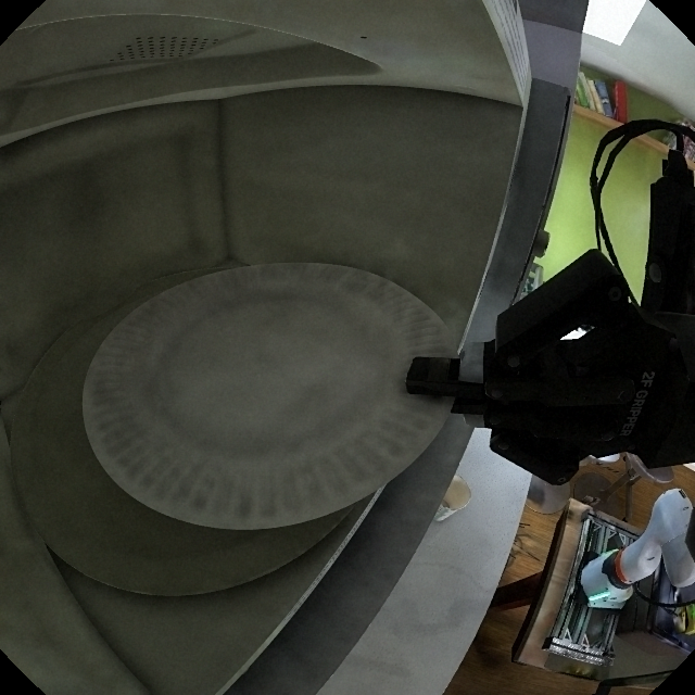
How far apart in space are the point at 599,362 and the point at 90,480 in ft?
0.857

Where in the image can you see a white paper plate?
[272, 415]

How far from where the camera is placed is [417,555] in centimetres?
59.0

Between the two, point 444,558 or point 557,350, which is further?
point 444,558

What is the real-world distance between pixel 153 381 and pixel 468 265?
0.227m

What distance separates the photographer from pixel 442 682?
1.158 feet

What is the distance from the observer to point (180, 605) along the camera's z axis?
98 mm

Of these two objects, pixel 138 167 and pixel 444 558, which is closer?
pixel 138 167

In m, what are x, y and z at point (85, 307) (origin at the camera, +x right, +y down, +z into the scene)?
(-0.259, -0.039, 0.236)

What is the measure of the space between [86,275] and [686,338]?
42.5 centimetres

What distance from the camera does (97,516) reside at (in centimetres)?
11.5

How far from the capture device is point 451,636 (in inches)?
17.15

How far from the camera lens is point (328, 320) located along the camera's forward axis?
0.218 meters

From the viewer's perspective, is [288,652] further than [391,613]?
No

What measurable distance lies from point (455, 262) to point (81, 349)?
0.321 metres

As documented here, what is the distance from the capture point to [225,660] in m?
0.081

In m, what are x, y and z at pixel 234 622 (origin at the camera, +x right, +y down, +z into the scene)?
(-0.050, 0.122, 0.097)

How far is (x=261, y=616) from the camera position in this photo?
102 mm
